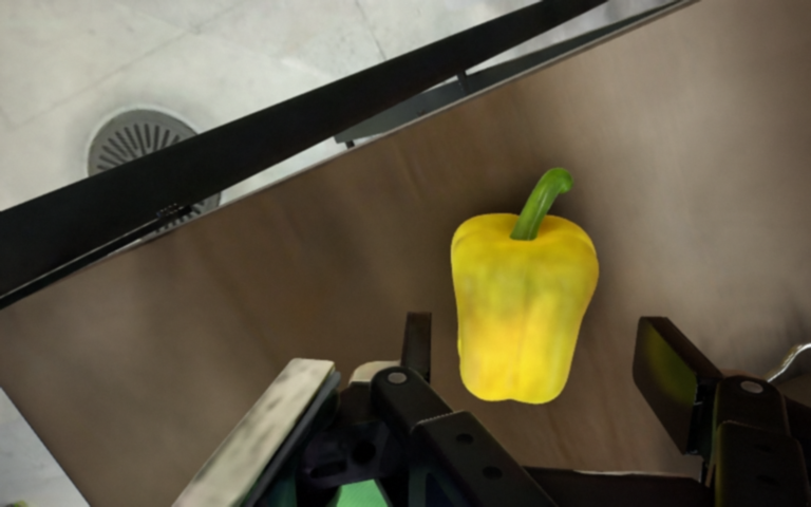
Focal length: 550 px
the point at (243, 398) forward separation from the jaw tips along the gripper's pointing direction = 1.4 inches
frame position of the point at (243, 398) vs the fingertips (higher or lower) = lower
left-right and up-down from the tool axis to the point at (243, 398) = left 4.2 inches, then down 1.9 inches
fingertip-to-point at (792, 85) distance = 4.5 inches
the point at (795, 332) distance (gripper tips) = 4.3 inches
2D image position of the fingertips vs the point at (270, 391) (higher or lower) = higher
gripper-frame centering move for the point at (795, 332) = right 4.0 inches, then down 0.5 inches
